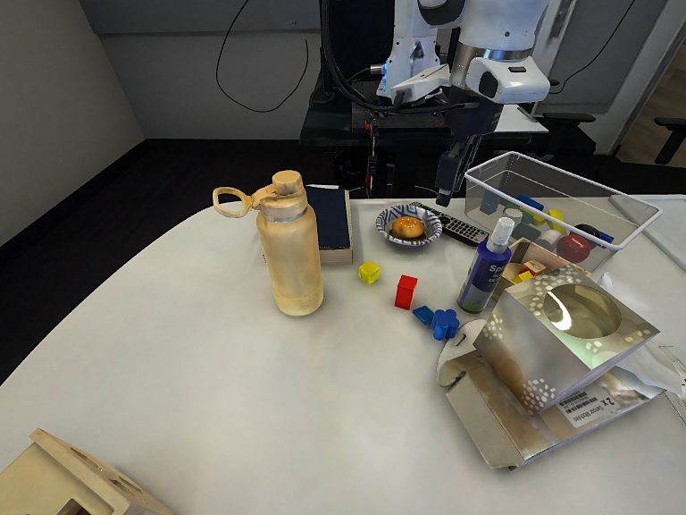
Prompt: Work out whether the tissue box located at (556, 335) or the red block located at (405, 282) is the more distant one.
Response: the red block

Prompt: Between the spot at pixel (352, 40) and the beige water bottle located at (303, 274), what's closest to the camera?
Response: the beige water bottle located at (303, 274)

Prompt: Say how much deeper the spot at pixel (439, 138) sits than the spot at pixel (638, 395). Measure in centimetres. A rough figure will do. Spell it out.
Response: thirty-nine centimetres

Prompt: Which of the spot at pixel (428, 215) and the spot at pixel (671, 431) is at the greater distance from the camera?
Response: the spot at pixel (428, 215)

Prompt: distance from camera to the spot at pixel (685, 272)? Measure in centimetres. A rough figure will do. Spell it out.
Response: sixty-three centimetres

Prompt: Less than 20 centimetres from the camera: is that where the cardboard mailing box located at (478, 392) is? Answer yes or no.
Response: no

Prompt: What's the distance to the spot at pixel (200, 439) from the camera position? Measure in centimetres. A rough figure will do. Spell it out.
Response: forty-two centimetres

